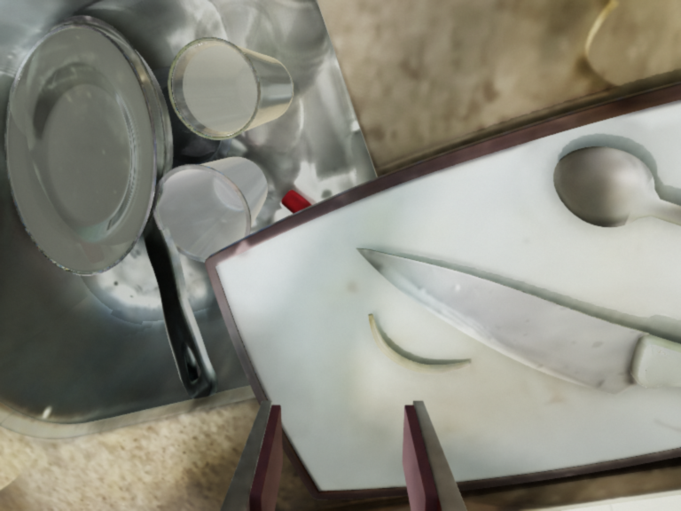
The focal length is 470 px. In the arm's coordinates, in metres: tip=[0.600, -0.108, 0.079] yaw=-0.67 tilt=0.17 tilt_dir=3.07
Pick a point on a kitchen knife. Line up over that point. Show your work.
Kitchen knife: pixel (435, 287)
Where the gripper would land: (372, 275)
Error right in the image ≈ 0.039 m
Error up in the image ≈ -0.004 m
Image right, in the arm's axes = (cos(yaw), sin(yaw)) = (cos(-0.67), sin(-0.67)) = (0.784, -0.621)
Image up, in the arm's axes = (-sin(yaw), cos(yaw)) = (0.621, 0.784)
Move = error right · image right + error up · image up = 0.039 · (0.784, -0.621) + (-0.004) · (0.621, 0.784) = (0.028, -0.027) m
Goal = tip + move = (0.600, -0.108) + (0.028, -0.027) = (0.628, -0.135) m
Length of the move = √(0.028² + (-0.027)²) = 0.039 m
Lined up before moving (within 0.02 m)? 0.039 ≥ 0.02, so no
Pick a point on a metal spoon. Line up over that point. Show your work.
Metal spoon: pixel (596, 170)
Where the gripper would land: (372, 275)
Error right in the image ≈ 0.116 m
Error up in the image ≈ 0.068 m
Image right, in the arm's axes = (cos(yaw), sin(yaw)) = (cos(-0.67), sin(-0.67)) = (0.784, -0.621)
Image up, in the arm's axes = (-sin(yaw), cos(yaw)) = (0.621, 0.784)
Move = error right · image right + error up · image up = 0.116 · (0.784, -0.621) + 0.068 · (0.621, 0.784) = (0.133, -0.019) m
Goal = tip + move = (0.600, -0.108) + (0.133, -0.019) = (0.733, -0.127) m
Length of the move = √(0.133² + (-0.019)²) = 0.134 m
Lined up before moving (within 0.02 m)? 0.134 ≥ 0.02, so no
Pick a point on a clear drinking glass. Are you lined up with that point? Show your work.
Clear drinking glass: pixel (254, 84)
Where the gripper would land: (372, 275)
Error right in the image ≈ -0.094 m
Error up in the image ≈ 0.108 m
Image right, in the arm's axes = (cos(yaw), sin(yaw)) = (cos(-0.67), sin(-0.67)) = (0.784, -0.621)
Image up, in the arm's axes = (-sin(yaw), cos(yaw)) = (0.621, 0.784)
Move = error right · image right + error up · image up = -0.094 · (0.784, -0.621) + 0.108 · (0.621, 0.784) = (-0.007, 0.143) m
Goal = tip + move = (0.600, -0.108) + (-0.007, 0.143) = (0.593, 0.035) m
Length of the move = √((-0.007)² + 0.143²) = 0.143 m
Lined up (within 0.02 m)? 0.143 ≥ 0.02, so no
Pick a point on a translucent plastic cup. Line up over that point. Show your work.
Translucent plastic cup: pixel (211, 217)
Where the gripper would land: (372, 275)
Error right in the image ≈ -0.170 m
Error up in the image ≈ -0.016 m, after correcting for the viewing angle (in raw pixels, the point is above the landing spot)
Image right, in the arm's axes = (cos(yaw), sin(yaw)) = (cos(-0.67), sin(-0.67)) = (0.784, -0.621)
Image up, in the arm's axes = (-sin(yaw), cos(yaw)) = (0.621, 0.784)
Move = error right · image right + error up · image up = -0.170 · (0.784, -0.621) + (-0.016) · (0.621, 0.784) = (-0.143, 0.093) m
Goal = tip + move = (0.600, -0.108) + (-0.143, 0.093) = (0.457, -0.015) m
Length of the move = √((-0.143)² + 0.093²) = 0.171 m
Lined up before moving (within 0.02 m)? 0.171 ≥ 0.02, so no
